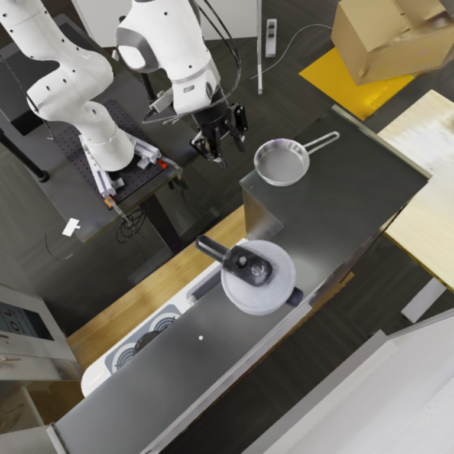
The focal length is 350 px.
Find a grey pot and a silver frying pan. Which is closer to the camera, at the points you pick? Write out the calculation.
Grey pot: pixel (295, 295), depth ≈ 59.6 cm
Silver frying pan: pixel (272, 155), depth ≈ 80.7 cm
Comparison: 59.6 < 80.7
Answer: grey pot
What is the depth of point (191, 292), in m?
1.069
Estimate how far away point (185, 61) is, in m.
0.584
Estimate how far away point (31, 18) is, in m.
0.822
